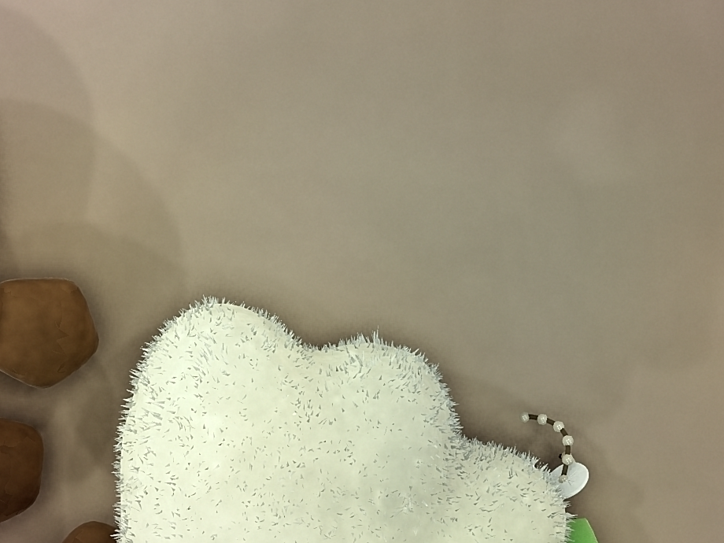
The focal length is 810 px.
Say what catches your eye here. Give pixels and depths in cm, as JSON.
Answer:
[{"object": "white plush toy", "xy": [322, 457], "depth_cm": 11.6}]

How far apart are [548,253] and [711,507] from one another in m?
0.060

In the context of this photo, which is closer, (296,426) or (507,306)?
(296,426)

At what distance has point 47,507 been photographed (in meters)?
0.154

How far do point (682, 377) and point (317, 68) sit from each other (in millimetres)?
90

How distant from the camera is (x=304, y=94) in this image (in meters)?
0.147

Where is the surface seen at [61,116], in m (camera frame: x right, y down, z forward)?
(-0.054, -0.028, 0.147)

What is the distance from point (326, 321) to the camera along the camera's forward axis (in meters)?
0.151

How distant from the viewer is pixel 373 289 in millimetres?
151

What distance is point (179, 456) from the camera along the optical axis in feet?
0.380

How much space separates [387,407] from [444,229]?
44mm

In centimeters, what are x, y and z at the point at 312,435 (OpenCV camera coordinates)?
(-0.7, 2.4, 11.7)

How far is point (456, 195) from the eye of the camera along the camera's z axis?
149mm

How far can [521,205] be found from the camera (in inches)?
5.90

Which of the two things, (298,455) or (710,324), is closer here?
(298,455)

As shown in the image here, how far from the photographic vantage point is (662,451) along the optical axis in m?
0.155
